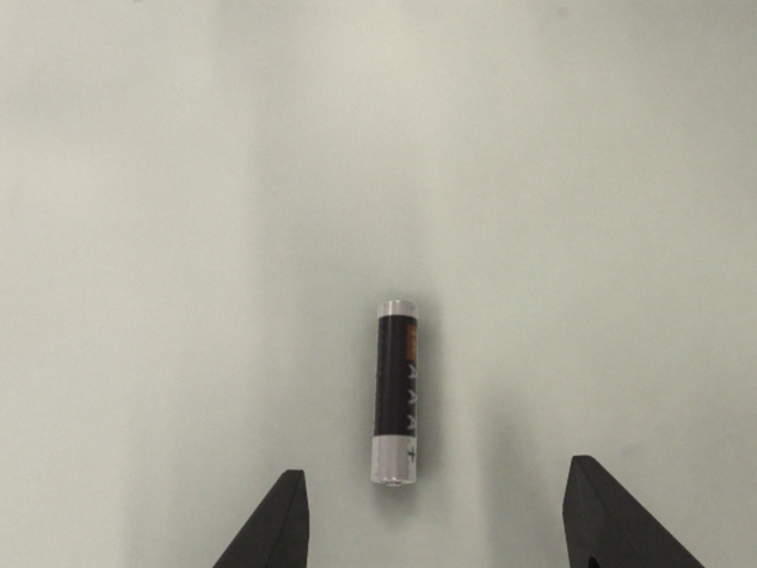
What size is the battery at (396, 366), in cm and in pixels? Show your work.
Physical span ≈ 4.4 cm
Edges: (392, 485), (399, 300)
Span in the image = √((399 − 392)² + (485 − 300)²) = 185 px
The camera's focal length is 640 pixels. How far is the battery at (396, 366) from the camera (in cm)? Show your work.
Distance from the camera = focal length × physical span ÷ span in the image = 640 × 4.4 ÷ 185 = 15.2 cm
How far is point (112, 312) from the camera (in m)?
0.168
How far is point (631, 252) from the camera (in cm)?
17.5
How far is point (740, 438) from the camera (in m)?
0.156
